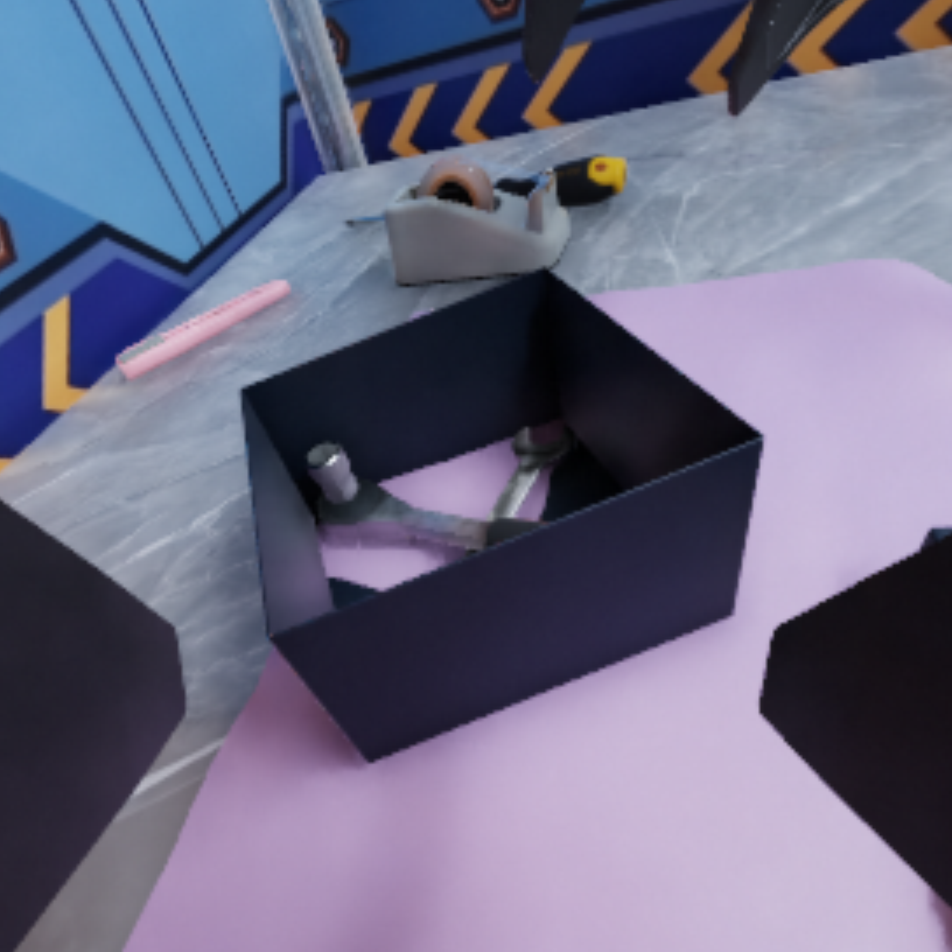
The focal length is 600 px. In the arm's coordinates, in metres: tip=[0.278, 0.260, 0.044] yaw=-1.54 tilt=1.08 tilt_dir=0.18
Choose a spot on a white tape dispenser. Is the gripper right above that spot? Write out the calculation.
White tape dispenser: at (474, 222)
Going straight down, the gripper lands at: (561, 897)
Gap right in the picture: about 0.004 m
Gap up in the picture: about 0.373 m
Picture right, in the arm's axes = (cos(yaw), sin(yaw)) = (cos(-1.54), sin(-1.54)) = (0.031, -1.000)
Picture up, in the arm's axes = (-sin(yaw), cos(yaw)) = (1.000, 0.031)
Move = gap right * picture right + gap up * picture up = 0.004 * (0.031, -1.000) + 0.373 * (1.000, 0.031) = (0.373, 0.008) m
Target = tip + move = (0.278, 0.260) + (0.373, 0.008) = (0.651, 0.268) m
Length of the move = sqrt(0.373^2 + 0.008^2) = 0.373 m
Lined up (within 0.02 m)? 0.373 >= 0.02, so no
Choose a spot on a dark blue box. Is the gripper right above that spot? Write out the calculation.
Dark blue box: at (491, 645)
Going straight down, the gripper lands at: (561, 897)
Gap right in the picture: about -0.007 m
Gap up in the picture: about 0.054 m
Picture right, in the arm's axes = (cos(yaw), sin(yaw)) = (cos(-1.54), sin(-1.54)) = (0.031, -1.000)
Picture up, in the arm's axes = (-sin(yaw), cos(yaw)) = (1.000, 0.031)
Move = gap right * picture right + gap up * picture up = -0.007 * (0.031, -1.000) + 0.054 * (1.000, 0.031) = (0.054, 0.009) m
Target = tip + move = (0.278, 0.260) + (0.054, 0.009) = (0.332, 0.269) m
Length of the move = sqrt(0.054^2 + 0.009^2) = 0.055 m
Lined up (within 0.02 m)? 0.055 >= 0.02, so no
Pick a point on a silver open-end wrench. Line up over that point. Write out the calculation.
Silver open-end wrench: at (558, 453)
Going straight down, the gripper lands at: (561, 897)
Gap right in the picture: about 0.024 m
Gap up in the picture: about 0.162 m
Picture right, in the arm's axes = (cos(yaw), sin(yaw)) = (cos(-1.54), sin(-1.54)) = (0.031, -1.000)
Picture up, in the arm's axes = (-sin(yaw), cos(yaw)) = (1.000, 0.031)
Move = gap right * picture right + gap up * picture up = 0.024 * (0.031, -1.000) + 0.162 * (1.000, 0.031) = (0.163, -0.019) m
Target = tip + move = (0.278, 0.260) + (0.163, -0.019) = (0.441, 0.241) m
Length of the move = sqrt(0.163^2 + (-0.019)^2) = 0.164 m
Lined up before the move (within 0.02 m)? 0.164 >= 0.02, so no
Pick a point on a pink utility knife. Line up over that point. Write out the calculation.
Pink utility knife: at (183, 337)
Going straight down, the gripper lands at: (561, 897)
Gap right in the picture: about -0.218 m
Gap up in the picture: about 0.377 m
Picture right, in the arm's axes = (cos(yaw), sin(yaw)) = (cos(-1.54), sin(-1.54)) = (0.031, -1.000)
Picture up, in the arm's axes = (-sin(yaw), cos(yaw)) = (1.000, 0.031)
Move = gap right * picture right + gap up * picture up = -0.218 * (0.031, -1.000) + 0.377 * (1.000, 0.031) = (0.370, 0.230) m
Target = tip + move = (0.278, 0.260) + (0.370, 0.230) = (0.648, 0.490) m
Length of the move = sqrt(0.370^2 + 0.230^2) = 0.436 m
Lined up before the move (within 0.02 m)? 0.436 >= 0.02, so no
